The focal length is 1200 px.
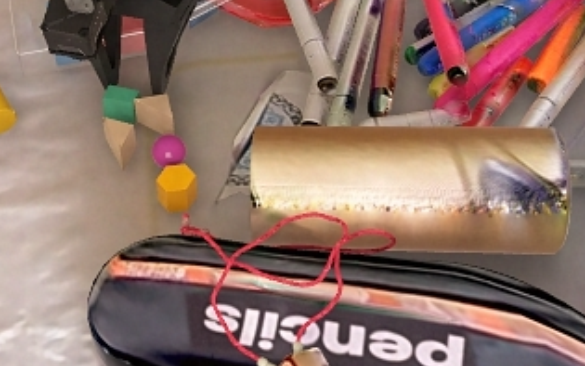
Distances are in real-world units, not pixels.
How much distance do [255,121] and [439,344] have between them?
0.209m

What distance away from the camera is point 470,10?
76.7cm

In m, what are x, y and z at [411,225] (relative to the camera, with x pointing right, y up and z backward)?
(0.059, -0.021, -0.620)

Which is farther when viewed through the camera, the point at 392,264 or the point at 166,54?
the point at 166,54

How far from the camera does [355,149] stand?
2.037ft

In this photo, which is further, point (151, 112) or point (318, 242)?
point (151, 112)

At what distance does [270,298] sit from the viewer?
579 mm

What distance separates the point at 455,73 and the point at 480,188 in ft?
0.343

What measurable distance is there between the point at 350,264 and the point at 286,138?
7.9 cm

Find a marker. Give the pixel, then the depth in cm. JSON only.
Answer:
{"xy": [500, 60], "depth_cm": 72.9}

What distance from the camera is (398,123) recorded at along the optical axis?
700 mm

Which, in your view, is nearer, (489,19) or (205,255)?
(205,255)

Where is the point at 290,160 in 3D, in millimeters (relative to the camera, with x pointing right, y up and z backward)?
(-1, 11, -616)

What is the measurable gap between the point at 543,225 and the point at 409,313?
0.095 m

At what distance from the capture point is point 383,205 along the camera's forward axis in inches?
24.24

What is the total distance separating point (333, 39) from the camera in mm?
742

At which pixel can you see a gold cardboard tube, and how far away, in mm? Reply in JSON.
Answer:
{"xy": [468, 166], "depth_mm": 617}

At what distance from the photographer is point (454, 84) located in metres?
0.701

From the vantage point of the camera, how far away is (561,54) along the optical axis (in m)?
0.738
